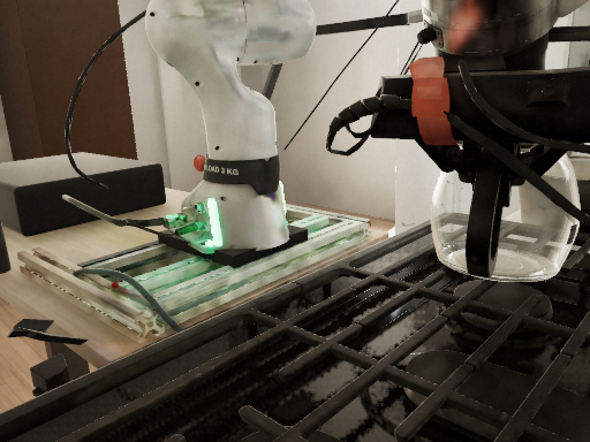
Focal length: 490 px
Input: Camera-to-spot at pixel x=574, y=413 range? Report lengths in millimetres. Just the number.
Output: 363
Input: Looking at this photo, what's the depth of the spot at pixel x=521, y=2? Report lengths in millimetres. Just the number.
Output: 288
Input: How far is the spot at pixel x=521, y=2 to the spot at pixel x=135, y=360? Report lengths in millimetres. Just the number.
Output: 372
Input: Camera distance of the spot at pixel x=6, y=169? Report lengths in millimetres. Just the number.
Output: 1253
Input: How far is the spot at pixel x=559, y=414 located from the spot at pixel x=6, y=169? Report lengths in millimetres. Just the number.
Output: 1322
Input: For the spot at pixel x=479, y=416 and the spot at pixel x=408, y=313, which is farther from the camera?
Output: spot at pixel x=408, y=313
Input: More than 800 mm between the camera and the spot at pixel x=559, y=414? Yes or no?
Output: No.
